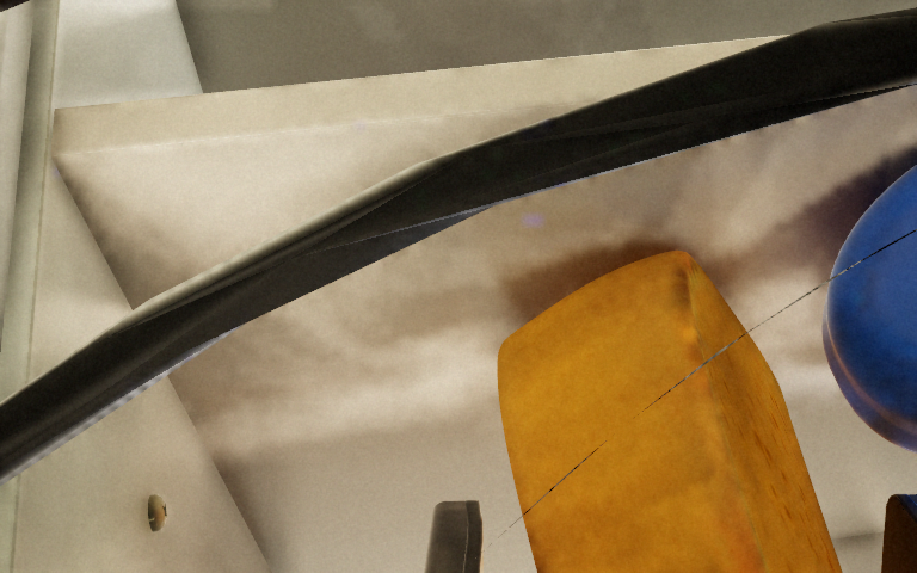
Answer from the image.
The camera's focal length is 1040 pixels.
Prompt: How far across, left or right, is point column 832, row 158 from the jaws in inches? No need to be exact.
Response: right: 1

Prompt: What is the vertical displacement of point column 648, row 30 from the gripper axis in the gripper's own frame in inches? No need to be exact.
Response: up: 3

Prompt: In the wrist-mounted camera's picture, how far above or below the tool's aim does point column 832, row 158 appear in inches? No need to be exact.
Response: up: 2

